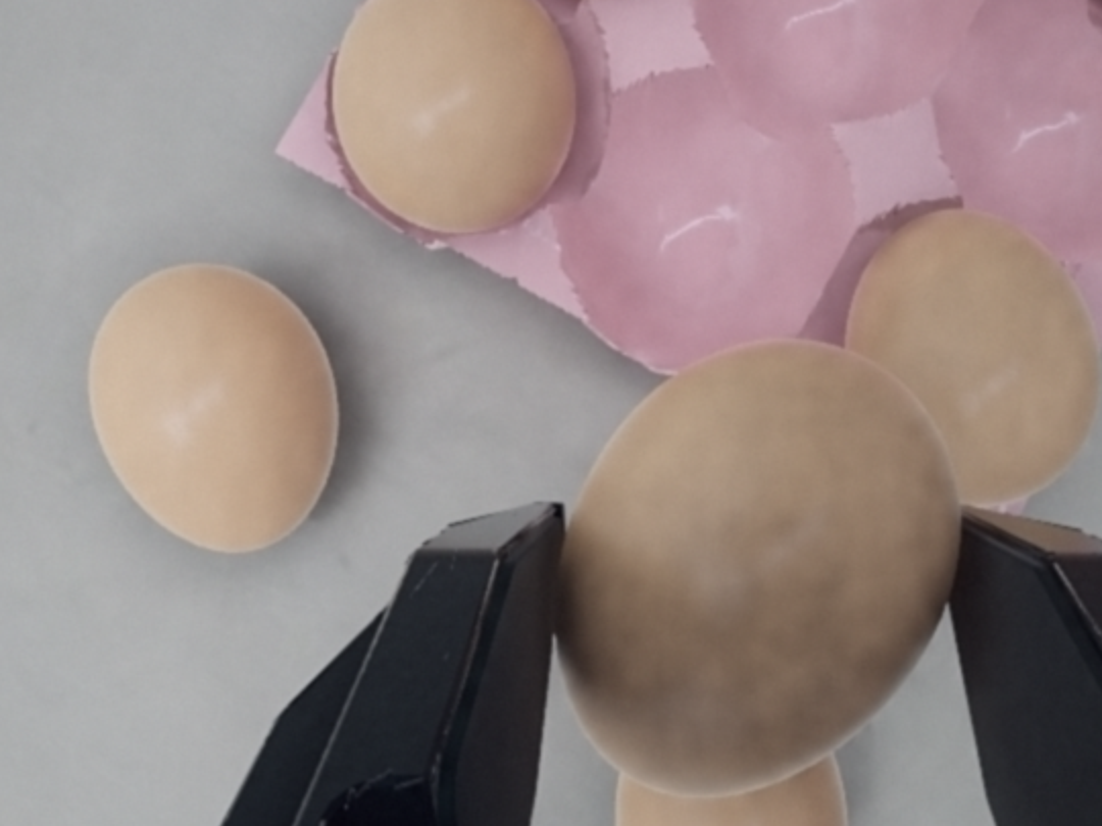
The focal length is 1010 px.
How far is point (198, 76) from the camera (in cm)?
20.5
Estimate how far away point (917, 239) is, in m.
0.159
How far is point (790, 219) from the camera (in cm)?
19.0
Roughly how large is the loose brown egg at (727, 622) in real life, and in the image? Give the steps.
Physical size ≈ 4.7 cm
Edges: (645, 787), (861, 356)
Size in the image = √((861 - 645)² + (787 - 356)²) = 482 px
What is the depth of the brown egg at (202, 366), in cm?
17.1
